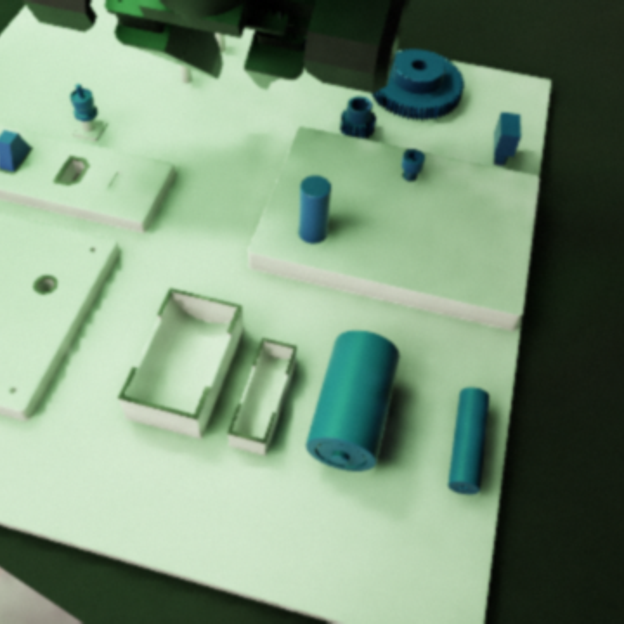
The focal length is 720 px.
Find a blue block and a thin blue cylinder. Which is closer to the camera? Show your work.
Blue block: pixel (512, 130), depth: about 43.4 cm
Thin blue cylinder: pixel (472, 397), depth: about 34.5 cm
Comparison: 34.5 < 43.4
Answer: thin blue cylinder
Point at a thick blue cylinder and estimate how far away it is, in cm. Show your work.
Location: (351, 397)
Opposite edges: (337, 467), (371, 333)
Size in the image = sqrt((371 - 337)^2 + (467 - 333)^2) = 138 px
Real size: about 6.4 cm
Depth = focal length * real size / size in the image = 720 * 6.4 / 138 = 33.4 cm
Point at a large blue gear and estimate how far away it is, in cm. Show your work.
Location: (427, 73)
Opposite edges: (403, 117), (441, 55)
Size in the image = sqrt((441 - 403)^2 + (117 - 55)^2) = 73 px
Real size: about 5.0 cm
Depth = focal length * real size / size in the image = 720 * 5.0 / 73 = 49.3 cm
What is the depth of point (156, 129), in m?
0.462
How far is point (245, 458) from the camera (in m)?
0.339
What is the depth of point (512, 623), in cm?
30.8
